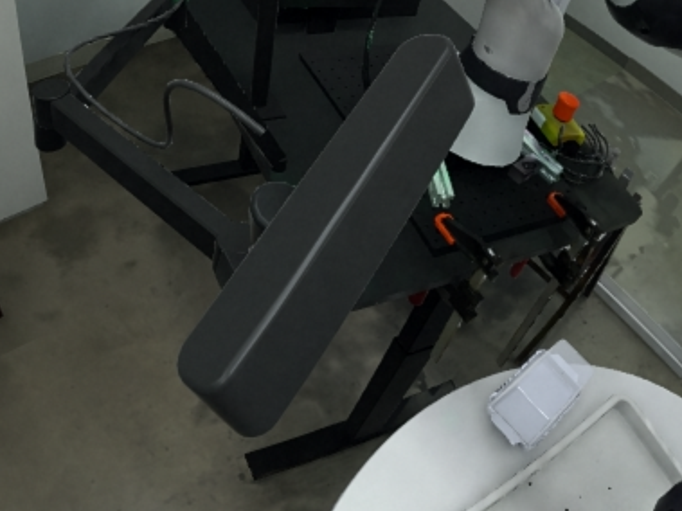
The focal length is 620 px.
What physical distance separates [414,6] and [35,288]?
124.9cm

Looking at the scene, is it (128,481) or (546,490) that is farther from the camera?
(128,481)

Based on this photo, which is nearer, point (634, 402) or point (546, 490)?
point (546, 490)

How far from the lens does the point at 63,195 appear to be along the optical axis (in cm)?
182.4

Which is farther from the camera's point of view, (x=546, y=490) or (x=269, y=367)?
(x=546, y=490)

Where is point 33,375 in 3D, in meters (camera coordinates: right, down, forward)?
(-0.782, 0.318, 1.434)

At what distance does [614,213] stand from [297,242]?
0.899 m

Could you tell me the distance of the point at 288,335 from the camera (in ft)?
0.657

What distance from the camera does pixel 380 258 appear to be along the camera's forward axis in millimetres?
230

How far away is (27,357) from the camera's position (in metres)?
1.460

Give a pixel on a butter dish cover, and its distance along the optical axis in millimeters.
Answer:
(531,402), 804 millimeters

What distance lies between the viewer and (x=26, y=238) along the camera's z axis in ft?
5.535

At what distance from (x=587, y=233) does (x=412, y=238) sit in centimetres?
26.8

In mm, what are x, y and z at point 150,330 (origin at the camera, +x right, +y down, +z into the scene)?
(-511, 205, 1607)

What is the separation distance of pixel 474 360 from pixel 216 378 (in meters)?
1.686

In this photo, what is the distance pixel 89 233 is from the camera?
5.764 ft

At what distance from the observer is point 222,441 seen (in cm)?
146.3

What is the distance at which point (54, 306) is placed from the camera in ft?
5.163
